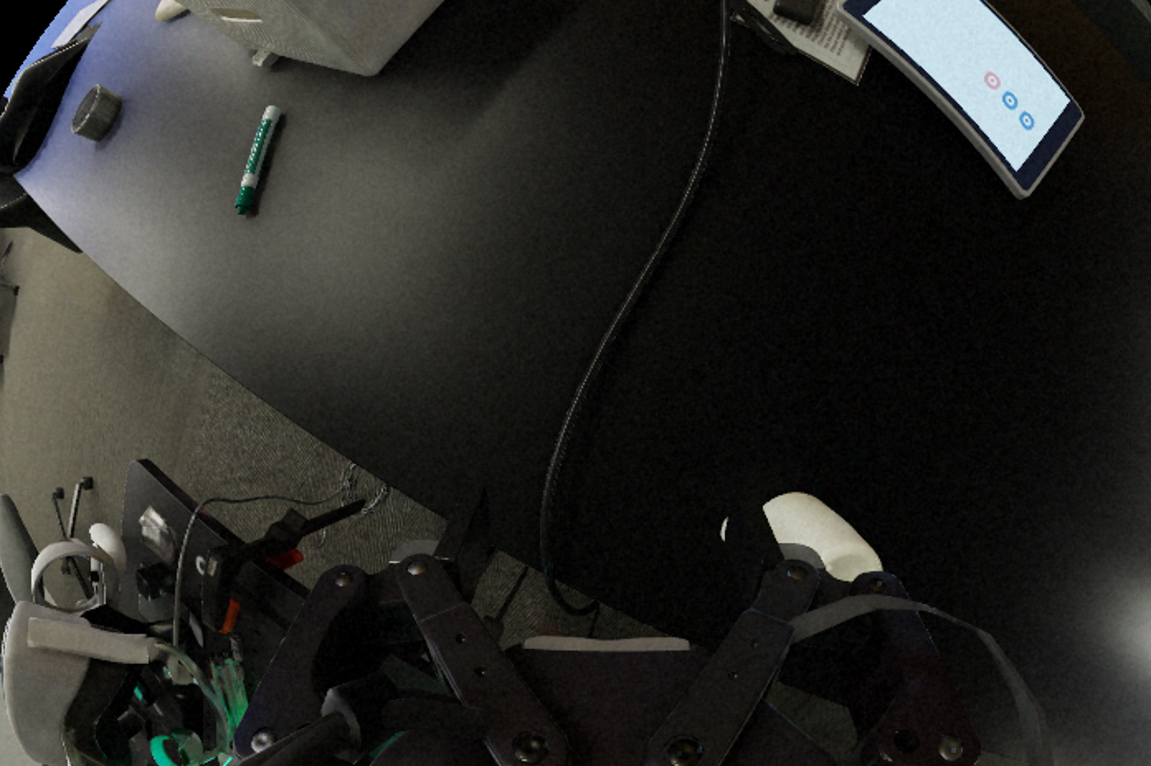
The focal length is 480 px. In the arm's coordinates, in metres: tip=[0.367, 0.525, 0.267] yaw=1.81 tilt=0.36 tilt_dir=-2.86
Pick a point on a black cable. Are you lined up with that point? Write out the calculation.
Black cable: at (562, 603)
Where the gripper would land: (612, 440)
Gap right in the image ≈ -0.041 m
Gap up in the image ≈ -0.136 m
Image right, in the arm's axes = (cos(yaw), sin(yaw)) = (cos(1.81), sin(1.81)) = (-0.237, 0.972)
Image up, in the arm's axes = (-sin(yaw), cos(yaw)) = (-0.972, -0.237)
Move = gap right · image right + gap up · image up = -0.041 · (-0.237, 0.972) + (-0.136) · (-0.972, -0.237) = (0.142, -0.008) m
New position = tip + move = (0.367, 0.525) + (0.142, -0.008) = (0.509, 0.517) m
Distance to move = √(0.142² + (-0.008)²) = 0.142 m
Lined up (within 0.02 m)? 0.142 ≥ 0.02, so no
